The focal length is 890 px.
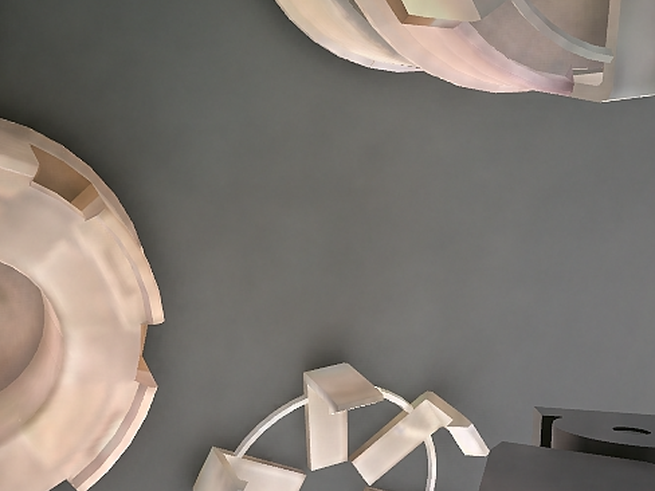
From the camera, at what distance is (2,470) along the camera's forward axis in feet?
0.434

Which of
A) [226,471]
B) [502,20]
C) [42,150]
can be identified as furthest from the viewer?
[226,471]

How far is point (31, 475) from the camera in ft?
0.442

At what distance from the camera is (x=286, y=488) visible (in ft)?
0.578

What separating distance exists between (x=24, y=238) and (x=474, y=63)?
0.066 m

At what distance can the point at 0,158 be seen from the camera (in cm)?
11.8

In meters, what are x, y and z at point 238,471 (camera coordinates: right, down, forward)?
(-0.017, 0.043, 0.170)

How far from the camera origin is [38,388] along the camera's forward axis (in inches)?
5.38

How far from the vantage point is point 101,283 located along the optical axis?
13.0cm

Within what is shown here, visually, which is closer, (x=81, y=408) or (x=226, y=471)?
(x=81, y=408)

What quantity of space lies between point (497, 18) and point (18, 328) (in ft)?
0.285

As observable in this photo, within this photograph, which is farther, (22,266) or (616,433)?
(22,266)

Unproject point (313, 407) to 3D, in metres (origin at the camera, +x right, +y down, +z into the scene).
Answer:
(-0.003, 0.031, 0.173)

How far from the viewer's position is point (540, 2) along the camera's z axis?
113 millimetres

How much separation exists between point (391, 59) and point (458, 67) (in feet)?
0.078

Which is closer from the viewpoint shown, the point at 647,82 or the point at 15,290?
the point at 647,82

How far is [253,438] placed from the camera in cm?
16.9

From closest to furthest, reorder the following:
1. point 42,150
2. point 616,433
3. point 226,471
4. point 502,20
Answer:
point 616,433, point 502,20, point 42,150, point 226,471

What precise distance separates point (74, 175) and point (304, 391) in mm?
64

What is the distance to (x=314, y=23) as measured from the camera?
0.479 ft

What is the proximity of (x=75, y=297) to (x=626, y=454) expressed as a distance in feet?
0.283

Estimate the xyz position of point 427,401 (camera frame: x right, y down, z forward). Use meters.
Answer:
(0.021, 0.032, 0.184)

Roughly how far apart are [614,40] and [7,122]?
0.284 ft
